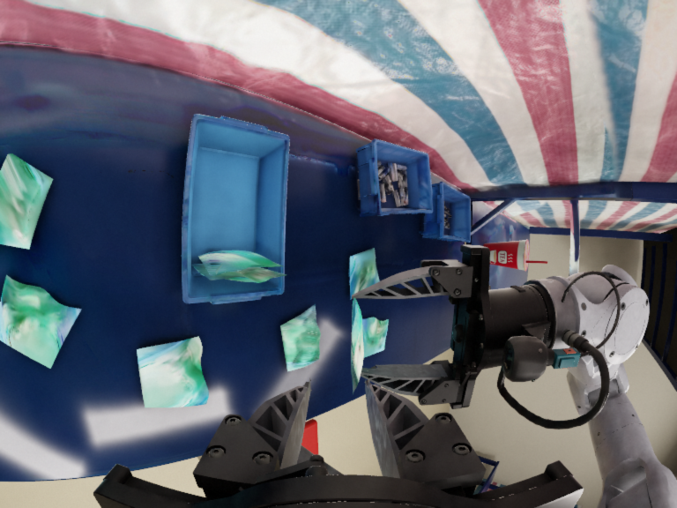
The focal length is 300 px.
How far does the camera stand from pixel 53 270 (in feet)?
0.522

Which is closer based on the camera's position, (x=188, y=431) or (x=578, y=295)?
(x=578, y=295)

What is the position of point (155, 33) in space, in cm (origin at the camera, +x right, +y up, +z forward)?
(-14.9, 18.0, 16.3)

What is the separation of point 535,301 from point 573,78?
0.295 meters

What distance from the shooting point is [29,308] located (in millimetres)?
138

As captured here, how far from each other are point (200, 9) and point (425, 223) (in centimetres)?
45.8

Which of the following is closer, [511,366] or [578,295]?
[511,366]

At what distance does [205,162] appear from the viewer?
0.249 m

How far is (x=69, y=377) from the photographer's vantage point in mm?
164

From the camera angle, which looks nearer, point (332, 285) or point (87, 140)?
point (87, 140)

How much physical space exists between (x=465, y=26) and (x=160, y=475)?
150.2cm

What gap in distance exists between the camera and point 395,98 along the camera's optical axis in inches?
13.27

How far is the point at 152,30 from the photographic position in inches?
6.22

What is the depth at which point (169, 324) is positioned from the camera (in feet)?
0.774

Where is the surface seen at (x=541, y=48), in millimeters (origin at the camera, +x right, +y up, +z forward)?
(217, 220, 210)

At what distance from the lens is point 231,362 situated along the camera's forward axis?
0.926ft

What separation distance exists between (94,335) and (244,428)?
20.2cm
